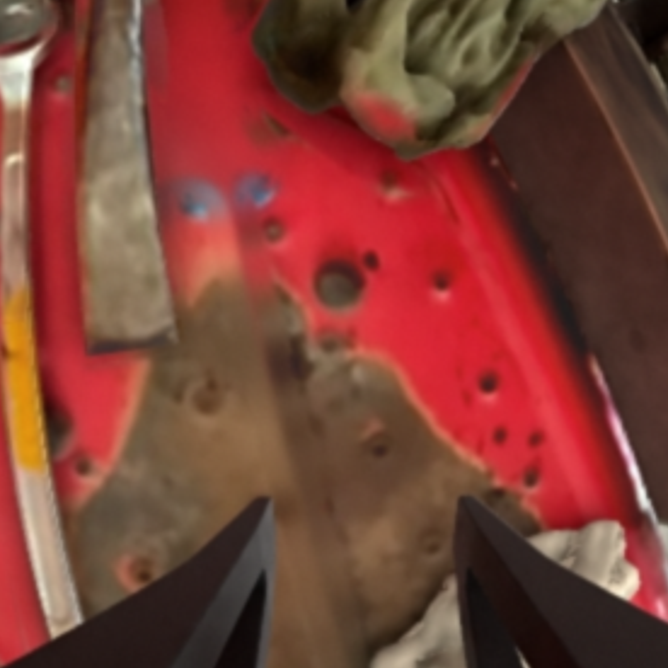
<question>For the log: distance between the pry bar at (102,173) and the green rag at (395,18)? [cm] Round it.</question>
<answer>10</answer>
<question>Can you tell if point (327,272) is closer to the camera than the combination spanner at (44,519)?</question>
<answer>No</answer>
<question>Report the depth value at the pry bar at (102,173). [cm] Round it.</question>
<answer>16</answer>
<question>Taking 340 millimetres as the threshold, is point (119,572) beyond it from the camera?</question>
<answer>No</answer>
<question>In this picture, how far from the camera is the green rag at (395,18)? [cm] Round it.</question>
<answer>15</answer>
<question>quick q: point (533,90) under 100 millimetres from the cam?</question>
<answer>No</answer>
